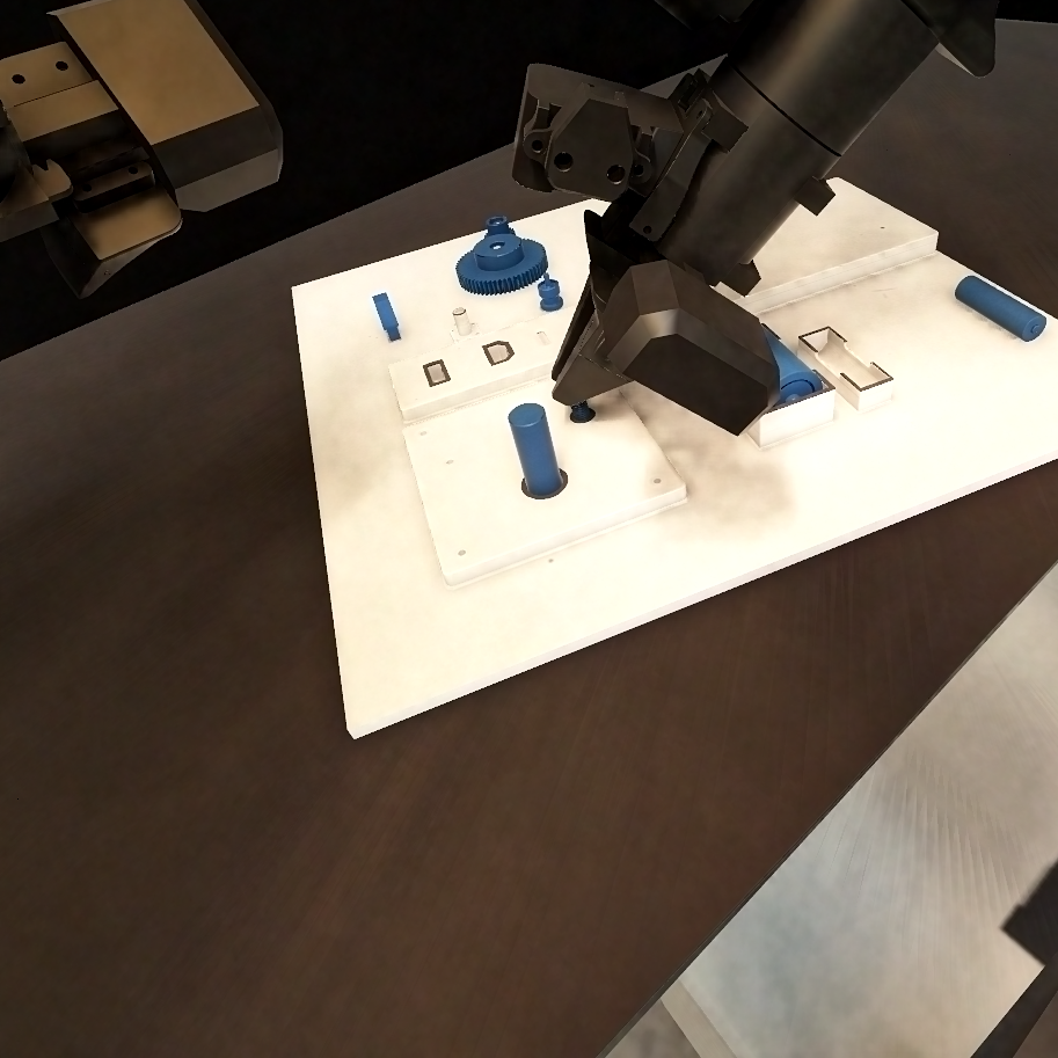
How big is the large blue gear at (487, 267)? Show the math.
Real span ≈ 6.2 cm
Endpoints: (456, 275), (545, 253)
Span in pixels = √((545 − 456)² + (275 − 253)²) = 92 px
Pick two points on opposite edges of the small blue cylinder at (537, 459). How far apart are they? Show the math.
Real span ≈ 4.3 cm
Endpoints: (523, 403), (546, 494)
Span in pixels = √((546 − 523)² + (494 − 403)²) = 94 px
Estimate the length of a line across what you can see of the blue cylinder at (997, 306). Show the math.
Real span ≈ 5.1 cm
Endpoints: (958, 283), (1041, 332)
Span in pixels = √((1041 − 958)² + (332 − 283)²) = 96 px
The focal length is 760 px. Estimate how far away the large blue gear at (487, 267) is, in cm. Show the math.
Distance from the camera = focal length × real span ÷ span in pixels = 760 × 6.2 ÷ 92 = 51.2 cm
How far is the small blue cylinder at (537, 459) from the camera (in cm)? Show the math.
Distance from the camera = focal length × real span ÷ span in pixels = 760 × 4.3 ÷ 94 = 34.8 cm
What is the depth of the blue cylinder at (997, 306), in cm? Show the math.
Distance from the camera = focal length × real span ÷ span in pixels = 760 × 5.1 ÷ 96 = 40.4 cm
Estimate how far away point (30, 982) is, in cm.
23.5
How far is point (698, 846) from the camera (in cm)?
23.6
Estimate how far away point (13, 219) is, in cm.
19.5
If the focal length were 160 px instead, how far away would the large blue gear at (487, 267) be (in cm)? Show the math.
Distance from the camera = focal length × real span ÷ span in pixels = 160 × 6.2 ÷ 92 = 10.8 cm
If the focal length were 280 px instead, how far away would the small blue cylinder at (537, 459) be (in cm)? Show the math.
Distance from the camera = focal length × real span ÷ span in pixels = 280 × 4.3 ÷ 94 = 12.8 cm
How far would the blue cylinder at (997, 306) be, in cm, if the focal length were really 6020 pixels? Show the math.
Distance from the camera = focal length × real span ÷ span in pixels = 6020 × 5.1 ÷ 96 = 319.8 cm
